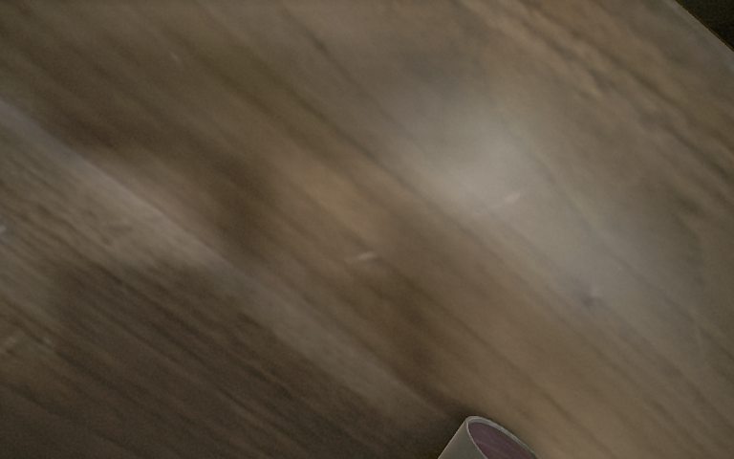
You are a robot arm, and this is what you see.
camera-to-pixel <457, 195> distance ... 11.8 cm
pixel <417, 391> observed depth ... 12.8 cm
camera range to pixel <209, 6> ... 11.0 cm
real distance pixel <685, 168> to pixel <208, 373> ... 12.6 cm
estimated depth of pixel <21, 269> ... 12.2 cm
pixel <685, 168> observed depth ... 11.6 cm
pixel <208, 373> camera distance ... 12.7 cm
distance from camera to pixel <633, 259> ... 12.1 cm
